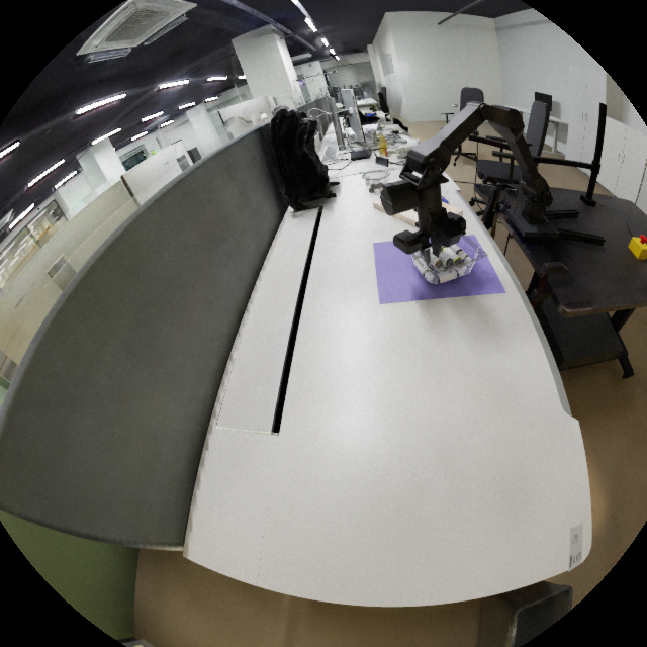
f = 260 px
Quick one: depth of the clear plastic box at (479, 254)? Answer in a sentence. Looking through the camera, the clear plastic box at (479, 254) is about 54.8 cm away.
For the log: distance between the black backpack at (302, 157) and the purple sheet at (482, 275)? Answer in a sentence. A straight line from the black backpack at (302, 157) to the purple sheet at (482, 275) would be 80.6 cm long.
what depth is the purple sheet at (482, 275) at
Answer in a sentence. From the viewpoint of this photo, the purple sheet at (482, 275) is 58.3 cm away.
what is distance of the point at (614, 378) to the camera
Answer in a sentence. Seen from the camera, the point at (614, 378) lies at a depth of 78.2 cm.
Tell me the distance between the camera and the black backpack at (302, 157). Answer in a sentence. The black backpack at (302, 157) appears at a camera distance of 90.6 cm.
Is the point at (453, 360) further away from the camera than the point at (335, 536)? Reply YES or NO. YES.
